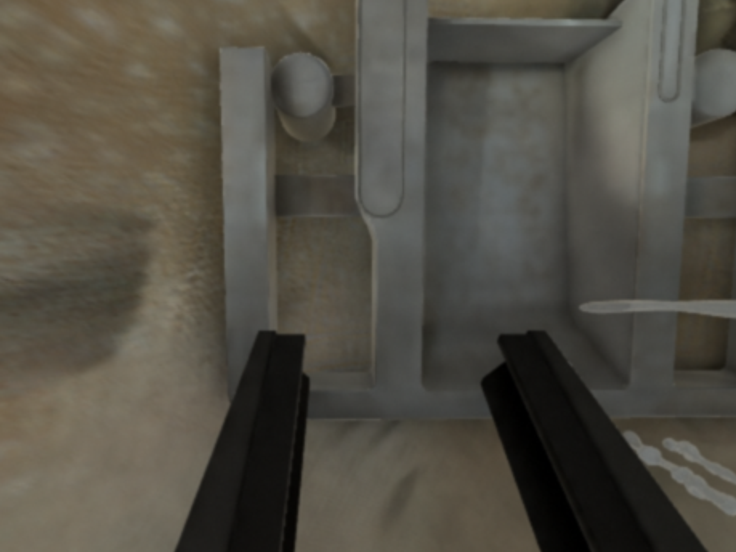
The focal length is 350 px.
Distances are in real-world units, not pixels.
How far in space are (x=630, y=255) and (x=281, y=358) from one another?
13.1 centimetres

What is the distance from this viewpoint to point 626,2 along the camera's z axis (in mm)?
133

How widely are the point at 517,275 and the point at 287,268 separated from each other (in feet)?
0.357

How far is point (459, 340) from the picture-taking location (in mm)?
151

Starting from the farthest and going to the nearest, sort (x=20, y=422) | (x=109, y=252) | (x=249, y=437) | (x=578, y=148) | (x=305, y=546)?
(x=578, y=148) > (x=305, y=546) > (x=109, y=252) > (x=20, y=422) > (x=249, y=437)

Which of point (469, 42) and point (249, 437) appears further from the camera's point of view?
point (469, 42)

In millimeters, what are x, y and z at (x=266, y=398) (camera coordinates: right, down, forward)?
(-22, 26, 75)

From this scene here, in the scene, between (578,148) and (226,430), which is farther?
(578,148)

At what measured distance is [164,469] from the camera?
12.0 cm

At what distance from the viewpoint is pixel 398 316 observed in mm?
127

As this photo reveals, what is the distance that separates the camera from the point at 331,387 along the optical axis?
131 mm

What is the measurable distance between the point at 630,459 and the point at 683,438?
5.75 inches

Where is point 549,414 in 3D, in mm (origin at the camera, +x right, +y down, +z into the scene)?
(37, 28, 76)

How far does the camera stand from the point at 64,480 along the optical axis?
100mm

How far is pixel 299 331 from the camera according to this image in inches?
6.69

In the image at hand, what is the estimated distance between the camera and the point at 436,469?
0.567 feet

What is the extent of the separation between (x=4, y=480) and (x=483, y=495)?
178mm
